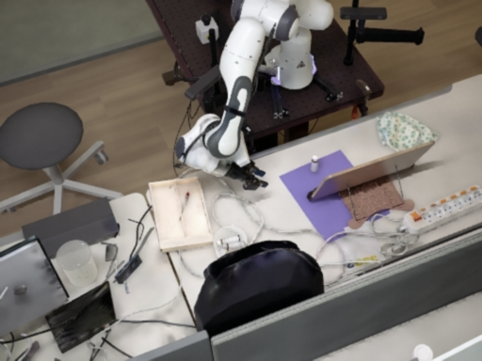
Operator: Is the wooden tray's width under 0.14 m?
[a] No
[b] Yes
Robot: a
